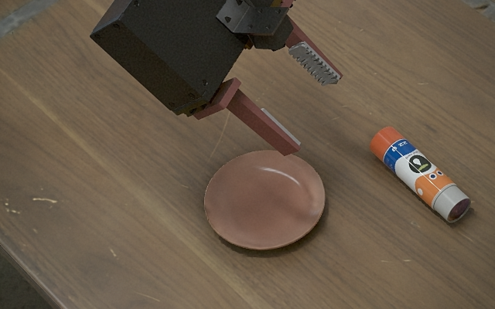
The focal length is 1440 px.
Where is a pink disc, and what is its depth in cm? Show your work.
Position in the image: (247, 191)
Opposite edges: (204, 199), (324, 199)
Apparent span = 324 - 204 = 120 px
True span ≈ 9.8 cm
Distance = focal length · true span / apparent span = 1440 · 9.8 / 120 = 117.6 cm
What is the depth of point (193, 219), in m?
1.18
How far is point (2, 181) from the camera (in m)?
1.22
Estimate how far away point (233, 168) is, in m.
1.19
